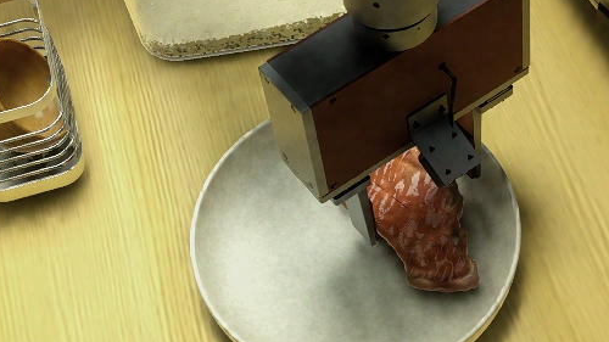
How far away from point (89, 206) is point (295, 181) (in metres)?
0.142

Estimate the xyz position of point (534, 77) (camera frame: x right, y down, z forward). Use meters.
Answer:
(0.160, -0.065, 0.926)

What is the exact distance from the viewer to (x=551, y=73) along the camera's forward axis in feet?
3.040

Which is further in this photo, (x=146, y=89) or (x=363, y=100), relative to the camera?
(x=146, y=89)

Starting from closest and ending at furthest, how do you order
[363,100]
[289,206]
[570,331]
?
[363,100], [570,331], [289,206]

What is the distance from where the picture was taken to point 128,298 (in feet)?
2.821

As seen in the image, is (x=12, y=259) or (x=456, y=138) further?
(x=12, y=259)

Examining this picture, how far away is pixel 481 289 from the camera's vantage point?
83.1 cm

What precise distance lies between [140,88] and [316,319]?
0.233 m

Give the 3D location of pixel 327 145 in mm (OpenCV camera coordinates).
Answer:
(12, -14, 719)

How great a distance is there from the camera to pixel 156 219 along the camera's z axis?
2.924 ft

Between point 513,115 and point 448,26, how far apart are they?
213mm

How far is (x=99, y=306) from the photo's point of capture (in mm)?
859

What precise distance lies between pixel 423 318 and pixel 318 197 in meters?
0.126

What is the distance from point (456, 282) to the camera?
821 mm

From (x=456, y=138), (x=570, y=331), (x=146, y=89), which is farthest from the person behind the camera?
(x=146, y=89)

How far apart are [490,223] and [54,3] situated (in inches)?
15.04

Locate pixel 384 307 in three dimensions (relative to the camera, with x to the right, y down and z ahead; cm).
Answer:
(5.0, 8.6, 83.2)

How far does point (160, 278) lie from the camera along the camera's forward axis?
86.6cm

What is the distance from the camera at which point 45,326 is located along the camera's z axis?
0.854m

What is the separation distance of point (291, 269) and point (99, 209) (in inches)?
5.70

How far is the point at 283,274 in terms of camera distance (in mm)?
851

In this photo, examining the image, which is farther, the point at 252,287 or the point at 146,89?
the point at 146,89
